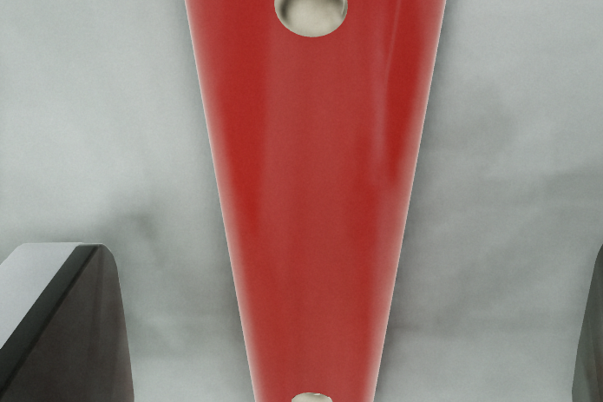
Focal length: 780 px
What is the depth gap between the gripper fingertips and the spot at pixel column 519, row 149, along the approach direction only? In centimetres, please.
Approx. 0.9 centimetres.
Figure out if the end effector must move up or down in its own image frame to point at the spot at pixel column 519, row 149.
Up.
the move, not forward, that aims the claw at the spot at pixel column 491, row 225? In centimetres, please.
Right by 1.5 centimetres / up by 0.2 centimetres.
vertical distance from gripper axis to the spot at pixel column 203, row 359 (end-effector frame)? In centimetres, please.
Down by 2.1 centimetres.
How far does the spot at pixel column 203, row 359 sit to either side of the jaws? In centimetres, please.
Left by 1.8 centimetres.
How much left-right adjustment before the fingers are lined up with the spot at pixel column 519, row 149? In centimetres, please.
Right by 1.6 centimetres.
How much reach is still needed along the approach axis to get level with the spot at pixel column 491, row 225? In centimetres, please.
Approx. 1.2 centimetres.
